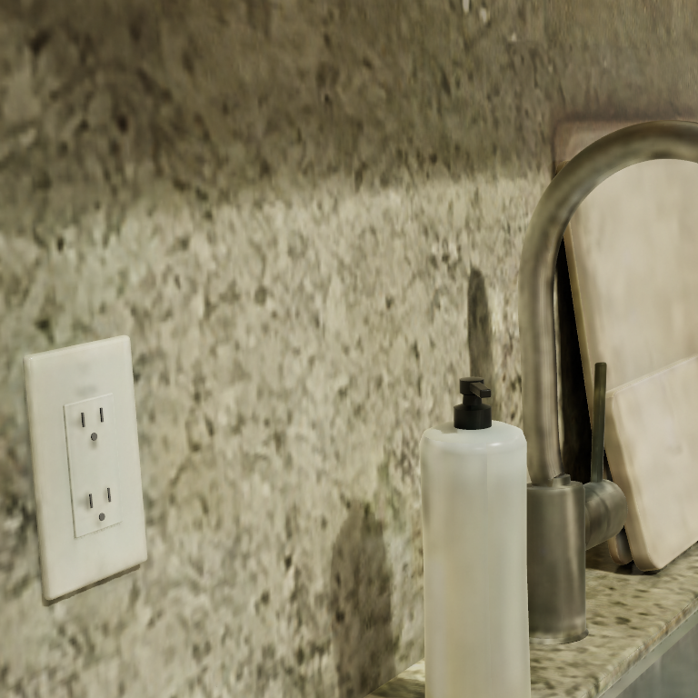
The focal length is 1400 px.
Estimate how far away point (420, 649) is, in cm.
96.0
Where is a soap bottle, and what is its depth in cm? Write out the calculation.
Pixel: (461, 645)
Opposite edges: (423, 560), (526, 558)
Size in pixels = √((526 − 423)² + (560 − 558)²) = 103 px
Real size ≈ 6.1 cm
Depth = focal length × real size ÷ size in pixels = 1400 × 6.1 ÷ 103 = 82.9 cm
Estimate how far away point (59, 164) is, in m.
0.66
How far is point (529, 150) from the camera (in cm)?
107.7
